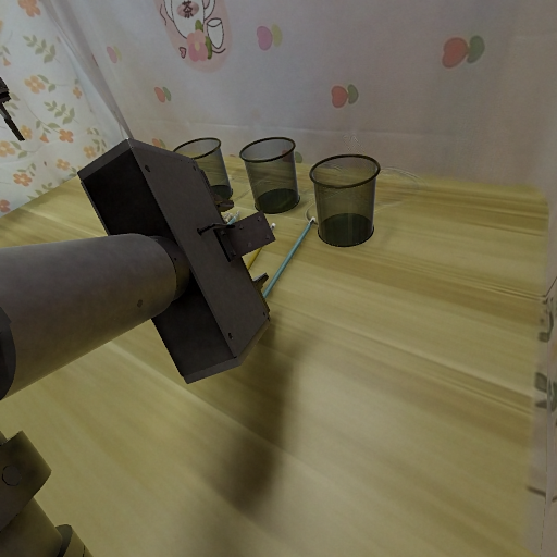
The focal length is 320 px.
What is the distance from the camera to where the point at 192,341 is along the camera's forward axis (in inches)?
7.94

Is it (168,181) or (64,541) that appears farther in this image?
(168,181)

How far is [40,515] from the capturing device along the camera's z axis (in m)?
0.08

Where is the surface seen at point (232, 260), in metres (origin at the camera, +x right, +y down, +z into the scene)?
(-0.036, -0.014, 0.243)

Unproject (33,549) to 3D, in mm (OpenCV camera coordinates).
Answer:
(-53, 59, 68)

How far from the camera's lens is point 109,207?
0.19 metres

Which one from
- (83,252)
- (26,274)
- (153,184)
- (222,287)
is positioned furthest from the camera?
(222,287)

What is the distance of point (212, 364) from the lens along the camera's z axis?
202 millimetres

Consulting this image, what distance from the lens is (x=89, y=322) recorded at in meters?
0.12

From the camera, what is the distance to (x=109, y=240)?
0.471 ft

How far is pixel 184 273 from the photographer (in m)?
0.18

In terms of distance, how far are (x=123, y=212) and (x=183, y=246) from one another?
0.141 ft

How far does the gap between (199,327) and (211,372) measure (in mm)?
31

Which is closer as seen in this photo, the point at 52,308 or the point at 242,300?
the point at 52,308

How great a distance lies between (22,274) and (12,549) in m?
0.07

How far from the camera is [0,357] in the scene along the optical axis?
0.09 m

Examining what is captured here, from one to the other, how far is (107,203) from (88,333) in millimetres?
109

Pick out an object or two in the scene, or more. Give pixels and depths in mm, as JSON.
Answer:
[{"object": "black mesh pen holder", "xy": [274, 170], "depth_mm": 495}, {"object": "light blue pencil", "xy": [294, 250], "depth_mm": 461}]
